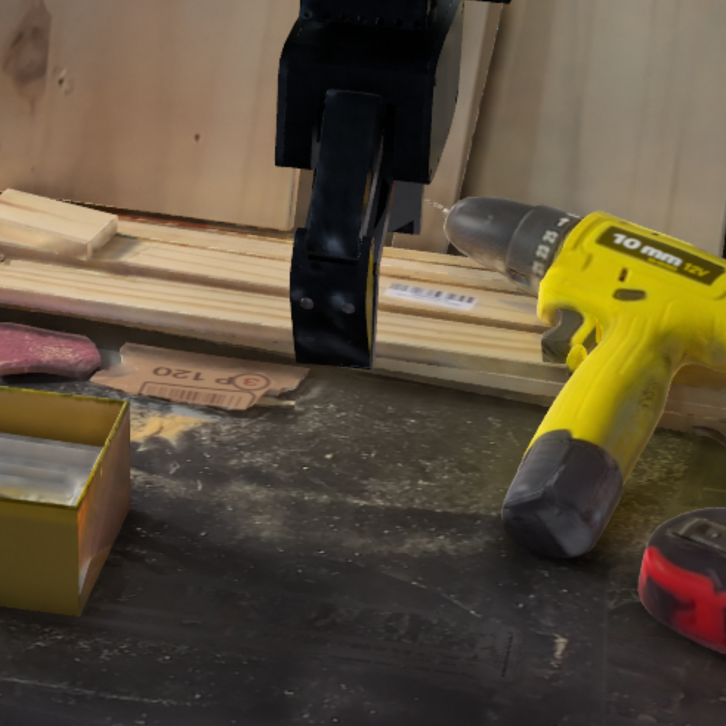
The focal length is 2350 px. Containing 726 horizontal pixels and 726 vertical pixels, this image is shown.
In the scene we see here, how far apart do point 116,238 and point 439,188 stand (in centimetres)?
16.2

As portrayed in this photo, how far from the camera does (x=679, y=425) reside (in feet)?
3.51

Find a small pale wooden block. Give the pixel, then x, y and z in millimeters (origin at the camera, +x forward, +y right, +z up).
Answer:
[51,224], at (1141, -151, 67)

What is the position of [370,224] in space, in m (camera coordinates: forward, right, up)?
(0.804, 0.003, 0.048)

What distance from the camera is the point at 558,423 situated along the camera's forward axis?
0.99m

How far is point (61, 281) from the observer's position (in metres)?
1.12

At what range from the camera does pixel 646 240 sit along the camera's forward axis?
1.07 metres

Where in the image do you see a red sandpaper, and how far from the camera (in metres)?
(39, 355), 1.098 metres

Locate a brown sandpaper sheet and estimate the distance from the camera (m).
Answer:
(191, 370), 1.100 m

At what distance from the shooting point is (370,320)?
804mm

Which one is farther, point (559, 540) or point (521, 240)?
point (521, 240)

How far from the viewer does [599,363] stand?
101.7 cm

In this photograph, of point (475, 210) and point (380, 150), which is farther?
point (475, 210)

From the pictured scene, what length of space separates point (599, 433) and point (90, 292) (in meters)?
0.27

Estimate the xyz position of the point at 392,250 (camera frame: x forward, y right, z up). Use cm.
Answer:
(116.0, 1.5, 5.5)

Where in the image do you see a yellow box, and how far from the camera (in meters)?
(37, 552), 0.912 meters

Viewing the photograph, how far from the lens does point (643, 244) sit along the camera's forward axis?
1.07m

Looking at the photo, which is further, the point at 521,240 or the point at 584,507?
the point at 521,240

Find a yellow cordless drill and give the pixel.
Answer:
[602,275]

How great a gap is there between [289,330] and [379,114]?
31.3cm

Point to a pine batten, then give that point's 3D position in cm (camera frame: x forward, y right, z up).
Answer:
[141,260], at (113.3, -10.7, 4.9)

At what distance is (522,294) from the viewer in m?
1.12

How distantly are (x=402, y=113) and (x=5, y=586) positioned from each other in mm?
265
